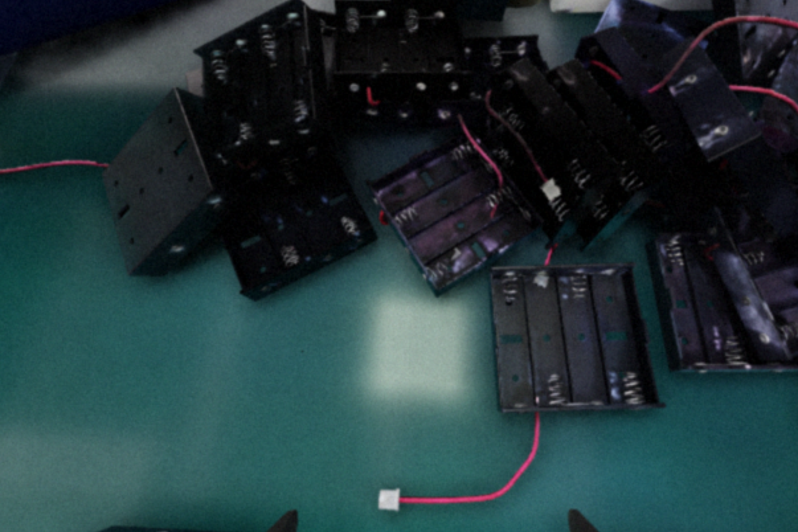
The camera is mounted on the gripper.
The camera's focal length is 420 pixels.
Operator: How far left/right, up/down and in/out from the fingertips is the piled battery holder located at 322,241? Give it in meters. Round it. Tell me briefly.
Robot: You'd move 0.05 m left, 0.07 m up and 0.09 m forward.
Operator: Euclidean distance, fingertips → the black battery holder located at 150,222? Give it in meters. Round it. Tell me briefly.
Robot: 0.16 m in a straight line.
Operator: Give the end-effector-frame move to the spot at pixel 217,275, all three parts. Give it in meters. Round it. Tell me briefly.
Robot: 0.10 m left, 0.05 m up and 0.08 m forward to get there.
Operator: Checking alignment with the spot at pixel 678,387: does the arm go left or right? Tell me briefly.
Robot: Right, I think.
